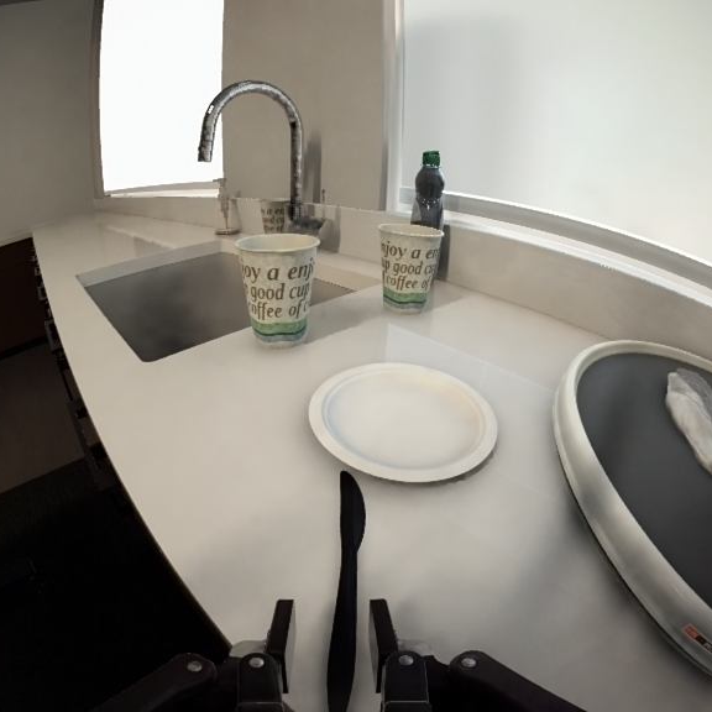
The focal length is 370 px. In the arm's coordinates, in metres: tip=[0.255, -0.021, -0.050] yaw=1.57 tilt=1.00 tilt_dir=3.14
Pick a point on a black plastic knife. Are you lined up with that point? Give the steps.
Black plastic knife: at (345, 628)
Where the gripper would land if it went straight down: (326, 638)
Error right in the picture ~ 0.009 m
Error up in the picture ~ 0.005 m
Picture right, in the arm's axes = (cos(yaw), sin(yaw)) = (cos(1.57), sin(1.57)) = (0.001, 1.000)
Picture up, in the arm's axes = (-sin(yaw), cos(yaw)) = (-1.000, 0.001)
Move = error right * picture right + error up * picture up = 0.009 * (0.001, 1.000) + 0.005 * (-1.000, 0.001) = (-0.005, 0.009) m
Target = tip + move = (0.255, -0.021) + (-0.005, 0.009) = (0.250, -0.012) m
Distance to move = sqrt((-0.005)**2 + 0.009**2) = 0.010 m
Lined up (within 0.02 m)? 0.010 < 0.02, so yes
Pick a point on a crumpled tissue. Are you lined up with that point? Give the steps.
Crumpled tissue: at (687, 398)
Where the gripper would land if it went straight down: (326, 638)
Error right in the picture ~ 0.355 m
Error up in the picture ~ 0.128 m
Picture right, in the arm's axes = (cos(yaw), sin(yaw)) = (cos(1.57), sin(1.57)) = (0.001, 1.000)
Picture up, in the arm's axes = (-sin(yaw), cos(yaw)) = (-1.000, 0.001)
Move = error right * picture right + error up * picture up = 0.355 * (0.001, 1.000) + 0.128 * (-1.000, 0.001) = (-0.128, 0.355) m
Target = tip + move = (0.255, -0.021) + (-0.128, 0.355) = (0.127, 0.334) m
Distance to move = sqrt((-0.128)**2 + 0.355**2) = 0.377 m
Lined up (within 0.02 m)? 0.377 >= 0.02, so no
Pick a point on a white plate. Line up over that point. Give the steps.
White plate: at (412, 438)
Where the gripper would land if it went straight down: (326, 638)
Error right in the picture ~ 0.067 m
Error up in the picture ~ 0.152 m
Picture right, in the arm's axes = (cos(yaw), sin(yaw)) = (cos(1.57), sin(1.57)) = (0.001, 1.000)
Picture up, in the arm's axes = (-sin(yaw), cos(yaw)) = (-1.000, 0.001)
Move = error right * picture right + error up * picture up = 0.067 * (0.001, 1.000) + 0.152 * (-1.000, 0.001) = (-0.152, 0.067) m
Target = tip + move = (0.255, -0.021) + (-0.152, 0.067) = (0.103, 0.046) m
Distance to move = sqrt((-0.152)**2 + 0.067**2) = 0.166 m
Already lined up (within 0.02 m)? 0.166 >= 0.02, so no
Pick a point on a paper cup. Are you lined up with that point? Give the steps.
Paper cup: at (267, 292)
Where the gripper would land if it went straight down: (326, 638)
Error right in the picture ~ -0.058 m
Error up in the picture ~ 0.289 m
Picture right, in the arm's axes = (cos(yaw), sin(yaw)) = (cos(1.57), sin(1.57)) = (0.001, 1.000)
Picture up, in the arm's axes = (-sin(yaw), cos(yaw)) = (-1.000, 0.001)
Move = error right * picture right + error up * picture up = -0.058 * (0.001, 1.000) + 0.289 * (-1.000, 0.001) = (-0.289, -0.058) m
Target = tip + move = (0.255, -0.021) + (-0.289, -0.058) = (-0.034, -0.079) m
Distance to move = sqrt((-0.289)**2 + (-0.058)**2) = 0.295 m
Lined up (within 0.02 m)? 0.295 >= 0.02, so no
